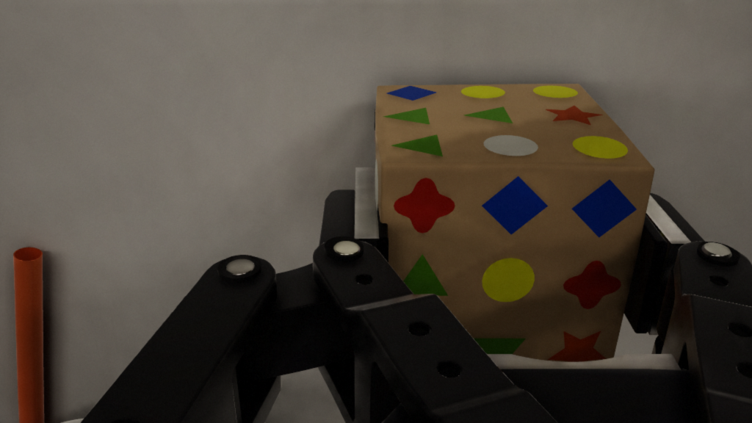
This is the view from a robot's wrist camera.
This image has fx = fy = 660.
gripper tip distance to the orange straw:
0.166 m
